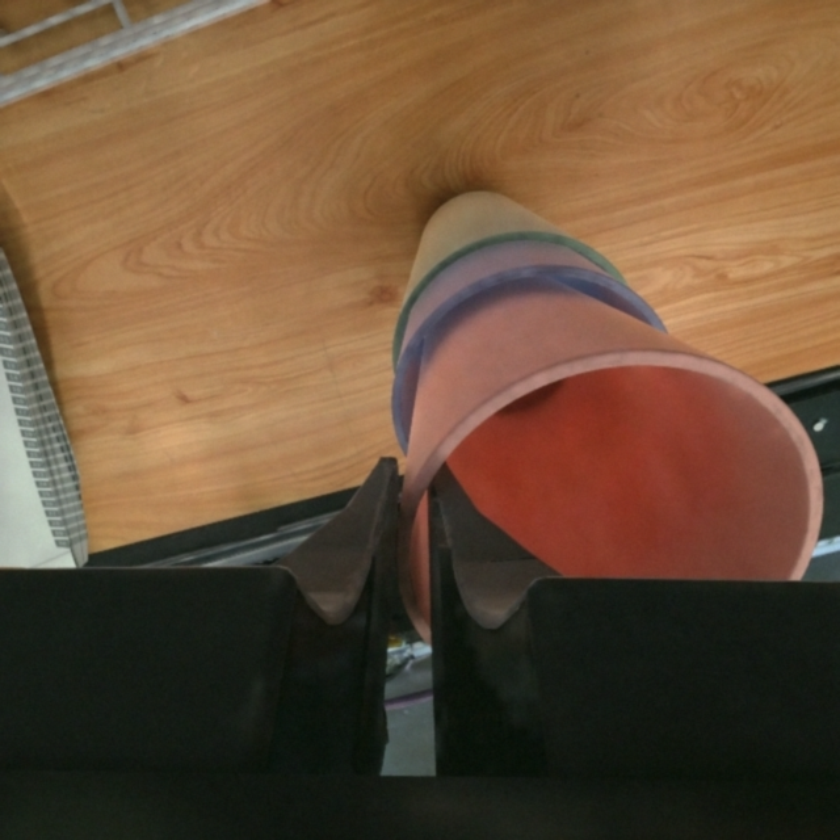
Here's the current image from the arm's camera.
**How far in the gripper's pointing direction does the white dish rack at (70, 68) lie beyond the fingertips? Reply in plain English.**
For the fingertips to be even with the white dish rack, the arm must advance 114 millimeters.

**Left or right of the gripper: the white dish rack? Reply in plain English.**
In the photo, the white dish rack is found to the left of the gripper.

